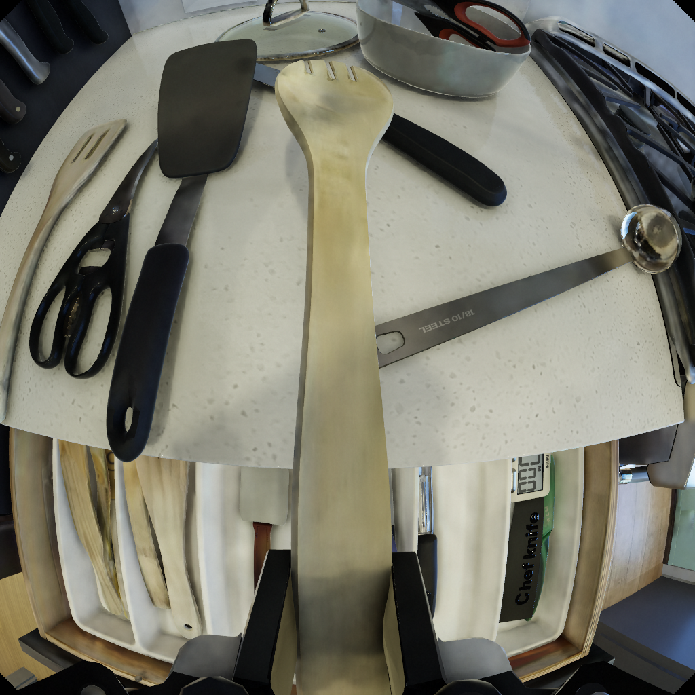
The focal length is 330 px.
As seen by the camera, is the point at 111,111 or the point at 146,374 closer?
the point at 146,374

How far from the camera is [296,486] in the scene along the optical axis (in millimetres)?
63

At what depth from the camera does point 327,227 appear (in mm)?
83

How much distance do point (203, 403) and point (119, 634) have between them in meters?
0.349

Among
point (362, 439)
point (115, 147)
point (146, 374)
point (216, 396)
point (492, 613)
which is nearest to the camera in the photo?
point (362, 439)

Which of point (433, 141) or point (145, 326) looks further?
point (433, 141)

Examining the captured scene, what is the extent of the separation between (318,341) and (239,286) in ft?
0.407

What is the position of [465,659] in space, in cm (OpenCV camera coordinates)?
(2.0, 5.4, 3.6)

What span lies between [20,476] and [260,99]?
445 mm

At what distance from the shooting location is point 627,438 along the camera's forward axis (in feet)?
0.810

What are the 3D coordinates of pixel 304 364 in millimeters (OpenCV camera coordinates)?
(-9, 4, 71)

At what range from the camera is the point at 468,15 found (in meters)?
0.221

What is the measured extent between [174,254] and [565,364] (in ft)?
0.807

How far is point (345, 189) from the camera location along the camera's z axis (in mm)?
90

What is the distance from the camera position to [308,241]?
0.274ft

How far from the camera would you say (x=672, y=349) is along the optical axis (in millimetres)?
187

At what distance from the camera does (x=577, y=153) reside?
0.773 feet
